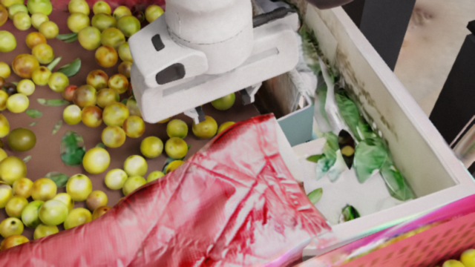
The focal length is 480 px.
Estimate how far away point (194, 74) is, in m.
0.491
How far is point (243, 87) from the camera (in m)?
0.574
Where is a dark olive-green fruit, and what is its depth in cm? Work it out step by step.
Position in the image: (28, 140)
Endpoints: (21, 127), (21, 152)
Span in pixels = 152 − 127 = 25 px
Physical span ≈ 3.7 cm
Distance from the camera = focal length × physical span ÷ span in pixels = 480 × 3.7 ÷ 25 = 71.0 cm
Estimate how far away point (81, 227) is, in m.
0.565
